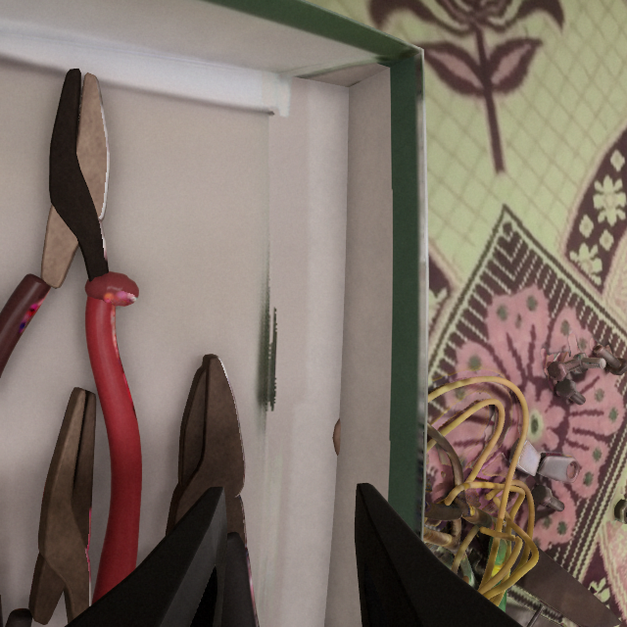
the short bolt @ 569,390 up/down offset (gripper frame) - Down by 8.0 centimeters.
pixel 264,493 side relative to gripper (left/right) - Left.
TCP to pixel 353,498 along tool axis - 9.7 centimeters.
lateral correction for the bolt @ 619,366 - Right.
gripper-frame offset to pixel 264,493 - Left by 1.3 centimeters, down by 8.0 centimeters, forward by 9.4 centimeters.
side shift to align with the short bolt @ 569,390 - Right by 15.6 centimeters.
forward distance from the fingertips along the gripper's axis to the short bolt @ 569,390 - 17.2 centimeters.
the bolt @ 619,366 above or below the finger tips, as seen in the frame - Above.
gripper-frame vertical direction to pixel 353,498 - Down.
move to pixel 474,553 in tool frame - Right by 9.6 centimeters, down by 15.2 centimeters, forward by 12.5 centimeters.
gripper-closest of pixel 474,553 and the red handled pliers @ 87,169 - The red handled pliers @ 87,169.
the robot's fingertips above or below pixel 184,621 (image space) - Above.
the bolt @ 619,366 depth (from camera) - 32.7 centimeters.
